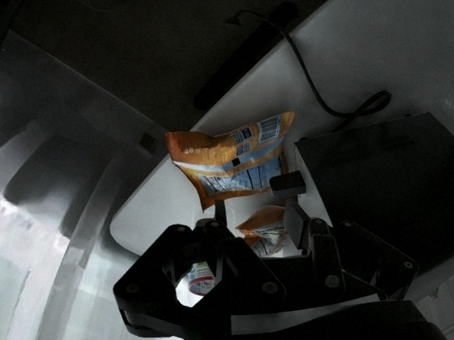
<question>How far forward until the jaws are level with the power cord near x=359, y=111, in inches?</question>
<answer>2.8 in</answer>
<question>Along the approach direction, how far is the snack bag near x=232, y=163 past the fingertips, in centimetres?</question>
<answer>8.4 cm</answer>
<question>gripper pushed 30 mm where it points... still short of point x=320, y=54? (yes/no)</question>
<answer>yes</answer>
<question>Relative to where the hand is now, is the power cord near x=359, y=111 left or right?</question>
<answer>right</answer>
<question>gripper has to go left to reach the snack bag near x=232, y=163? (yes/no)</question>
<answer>yes</answer>
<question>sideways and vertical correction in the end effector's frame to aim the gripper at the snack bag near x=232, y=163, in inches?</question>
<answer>0.4 in left, 0.6 in up</answer>
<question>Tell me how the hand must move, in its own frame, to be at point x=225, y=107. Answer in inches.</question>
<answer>0.7 in left, 3.1 in up, 3.9 in forward</answer>
